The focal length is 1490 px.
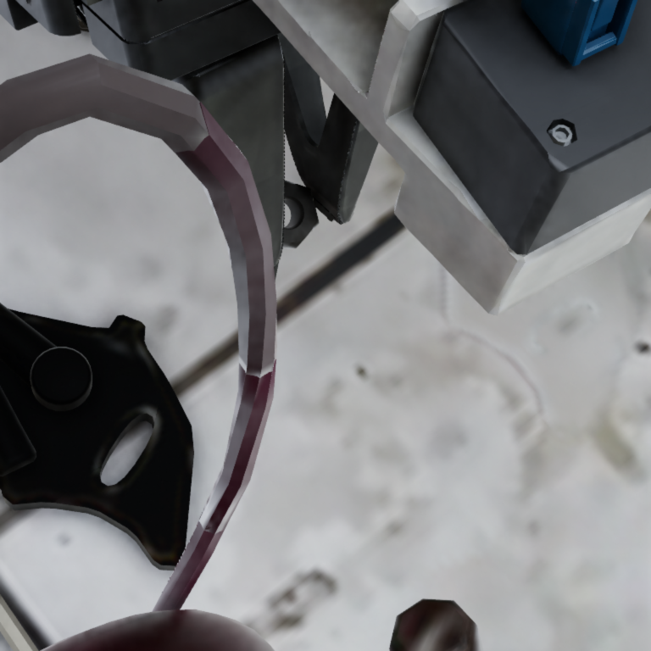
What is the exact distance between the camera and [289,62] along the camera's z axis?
325mm

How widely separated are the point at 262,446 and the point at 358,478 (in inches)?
1.22

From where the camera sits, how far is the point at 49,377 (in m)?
0.43

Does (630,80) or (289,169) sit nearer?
(630,80)

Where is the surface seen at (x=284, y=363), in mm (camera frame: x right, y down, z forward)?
(-13, 12, 465)

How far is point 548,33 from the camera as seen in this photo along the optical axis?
200 mm

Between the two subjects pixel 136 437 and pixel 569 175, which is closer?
pixel 569 175

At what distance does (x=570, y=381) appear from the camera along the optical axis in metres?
0.48

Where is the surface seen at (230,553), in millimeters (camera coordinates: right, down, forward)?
(-28, 68, 444)

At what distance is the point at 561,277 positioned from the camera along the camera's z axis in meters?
0.24

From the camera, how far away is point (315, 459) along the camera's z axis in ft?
1.50

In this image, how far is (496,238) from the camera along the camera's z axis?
21.8 cm

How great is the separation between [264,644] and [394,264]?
261 millimetres

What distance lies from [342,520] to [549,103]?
10.63 inches

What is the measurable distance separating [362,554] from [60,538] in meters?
0.09

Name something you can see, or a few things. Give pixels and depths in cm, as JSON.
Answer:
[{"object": "black kickstand", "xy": [80, 410], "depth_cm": 44.2}]

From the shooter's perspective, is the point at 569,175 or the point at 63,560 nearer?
the point at 569,175

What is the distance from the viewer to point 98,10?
25.4 cm
